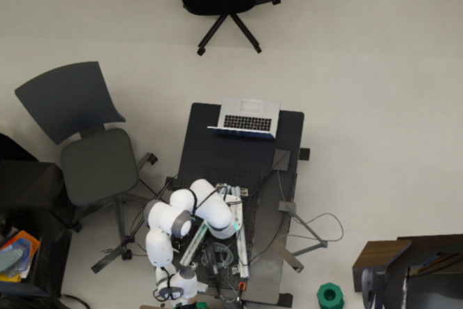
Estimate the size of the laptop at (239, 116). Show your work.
Real span ≈ 30.9 cm
Edge pixels: (219, 115), (277, 120)
Apparent span = √((277 − 219)² + (120 − 115)²) = 58 px
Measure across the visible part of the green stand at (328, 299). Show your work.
Real span ≈ 13.4 cm
Edge pixels: (318, 303), (342, 294)
Apparent span = √((342 − 318)² + (303 − 294)²) = 26 px
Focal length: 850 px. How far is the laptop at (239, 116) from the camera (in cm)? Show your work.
Depth = focal length × real span / apparent span = 850 × 30.9 / 58 = 452.8 cm
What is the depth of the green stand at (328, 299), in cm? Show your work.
Depth = focal length × real span / apparent span = 850 × 13.4 / 26 = 438.1 cm
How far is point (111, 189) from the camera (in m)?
4.680
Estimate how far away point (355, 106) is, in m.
5.107
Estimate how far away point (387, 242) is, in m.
4.193
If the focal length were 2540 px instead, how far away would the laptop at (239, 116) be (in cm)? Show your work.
Depth = focal length × real span / apparent span = 2540 × 30.9 / 58 = 1353.2 cm
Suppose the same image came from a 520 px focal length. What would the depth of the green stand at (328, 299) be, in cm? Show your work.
Depth = focal length × real span / apparent span = 520 × 13.4 / 26 = 268.0 cm
